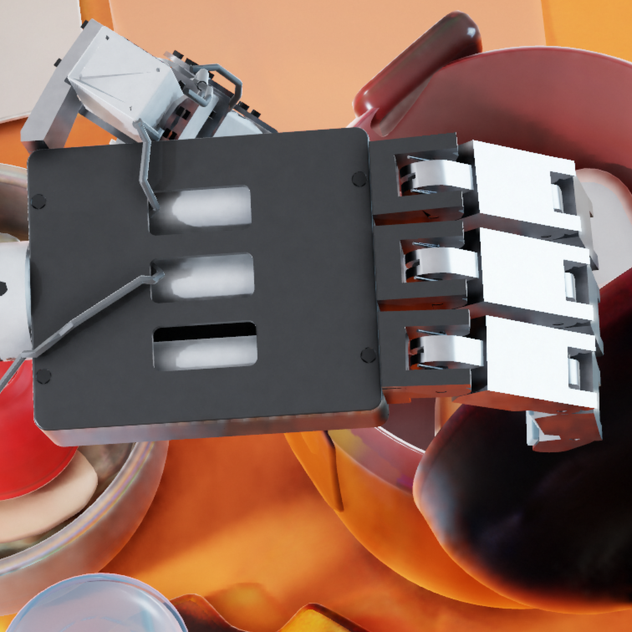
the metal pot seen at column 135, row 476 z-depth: 1596 mm
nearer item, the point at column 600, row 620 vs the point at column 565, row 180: The point at column 565, row 180
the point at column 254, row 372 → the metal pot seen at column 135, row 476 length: 533 mm
